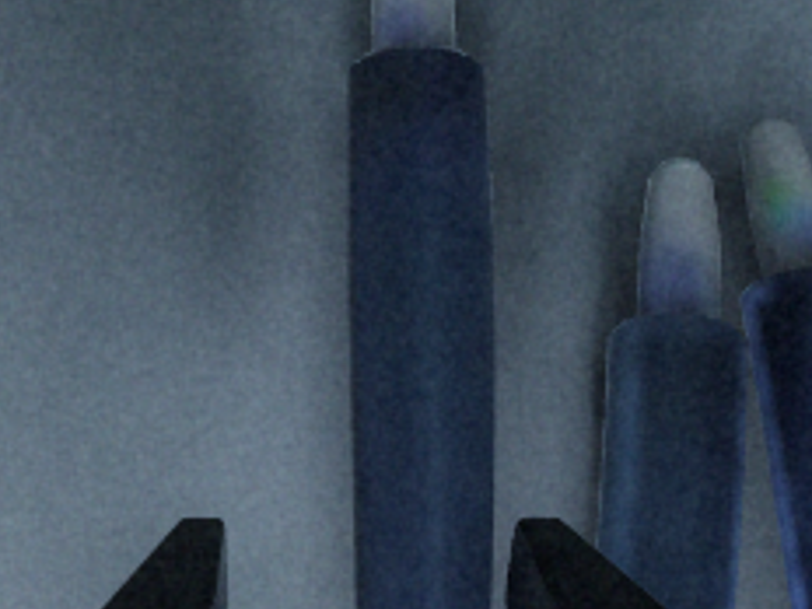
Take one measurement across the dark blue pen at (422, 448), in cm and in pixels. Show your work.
Real span: about 1.5 cm
Endpoints: (350, 448), (492, 448)
Span in pixels = 492 - 350 = 142 px
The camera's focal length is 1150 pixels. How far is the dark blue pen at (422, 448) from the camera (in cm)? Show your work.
Depth = focal length * real span / span in pixels = 1150 * 1.5 / 142 = 12.1 cm
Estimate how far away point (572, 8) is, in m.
0.144
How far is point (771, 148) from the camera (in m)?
0.130
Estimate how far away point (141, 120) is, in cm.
13.6
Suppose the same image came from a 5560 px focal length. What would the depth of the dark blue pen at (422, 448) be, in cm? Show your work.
Depth = focal length * real span / span in pixels = 5560 * 1.5 / 142 = 58.7 cm
